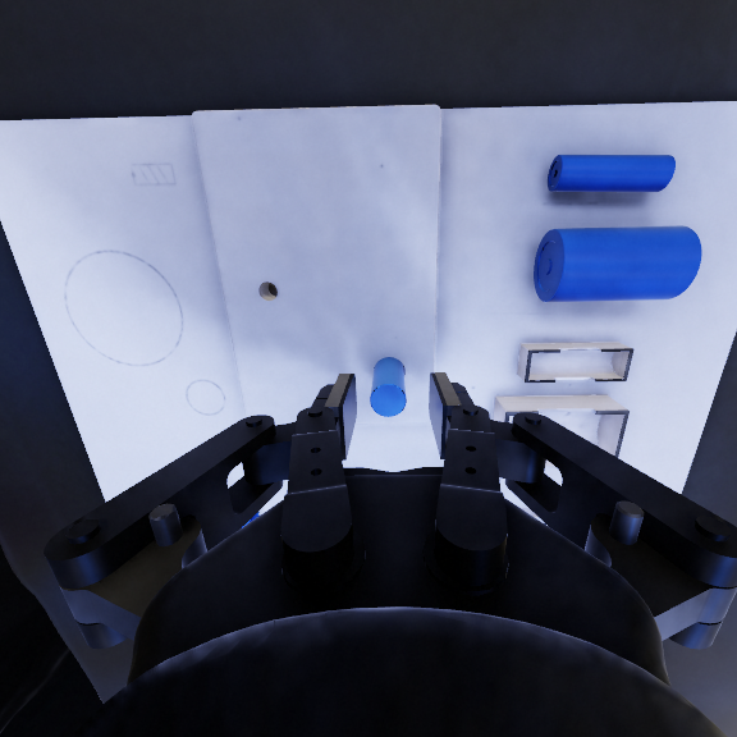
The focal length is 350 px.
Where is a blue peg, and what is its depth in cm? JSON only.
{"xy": [390, 371], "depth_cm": 16.5}
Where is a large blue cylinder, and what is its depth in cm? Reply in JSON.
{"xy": [640, 260], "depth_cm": 14.7}
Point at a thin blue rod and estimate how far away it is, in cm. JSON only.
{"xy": [567, 172], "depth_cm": 15.1}
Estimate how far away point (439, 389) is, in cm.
13.5
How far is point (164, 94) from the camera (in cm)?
16.1
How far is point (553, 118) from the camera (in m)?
0.157
